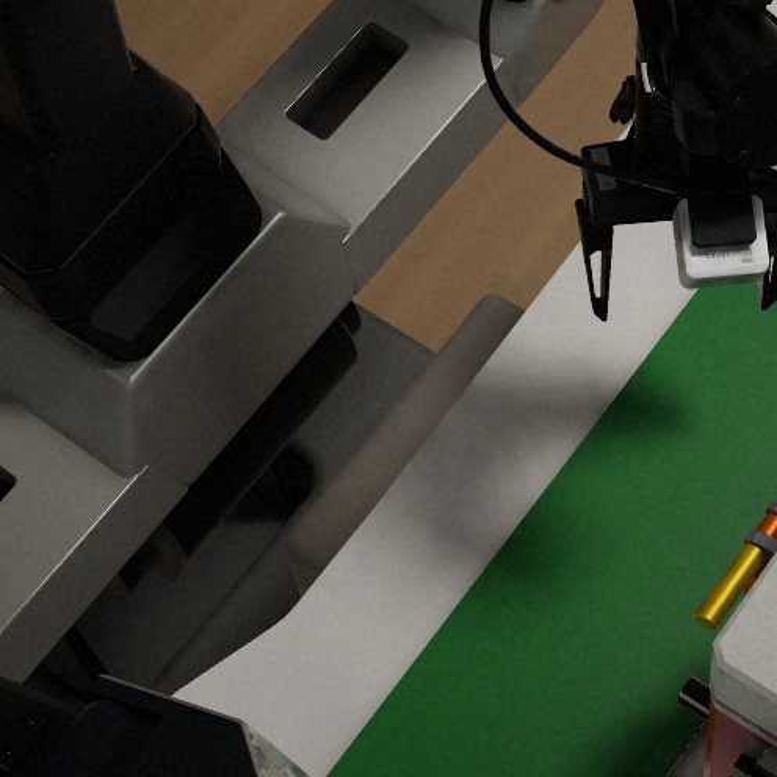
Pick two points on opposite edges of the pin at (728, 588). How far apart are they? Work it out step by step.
Real size ≈ 4.6 cm
Edge pixels: (702, 626), (758, 548)
Size in pixels = √((758 − 702)² + (626 − 548)²) = 96 px
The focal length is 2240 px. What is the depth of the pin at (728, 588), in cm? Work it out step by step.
Depth = focal length × real size / size in pixels = 2240 × 4.6 / 96 = 107.3 cm
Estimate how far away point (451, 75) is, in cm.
144.7
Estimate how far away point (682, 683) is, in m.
1.213
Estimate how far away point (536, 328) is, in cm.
132.9
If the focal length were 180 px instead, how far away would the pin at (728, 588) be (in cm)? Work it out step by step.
Depth = focal length × real size / size in pixels = 180 × 4.6 / 96 = 8.6 cm
